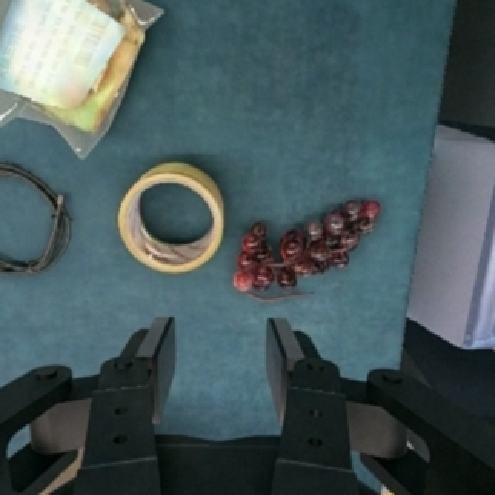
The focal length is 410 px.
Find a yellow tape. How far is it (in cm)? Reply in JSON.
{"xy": [137, 235], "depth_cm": 38.5}
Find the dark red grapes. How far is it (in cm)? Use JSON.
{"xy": [263, 279], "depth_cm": 39.1}
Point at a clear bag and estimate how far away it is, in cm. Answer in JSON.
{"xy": [63, 43], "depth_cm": 30.7}
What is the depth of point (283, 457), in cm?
6.8
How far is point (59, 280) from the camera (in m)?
0.44
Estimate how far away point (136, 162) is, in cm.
39.0
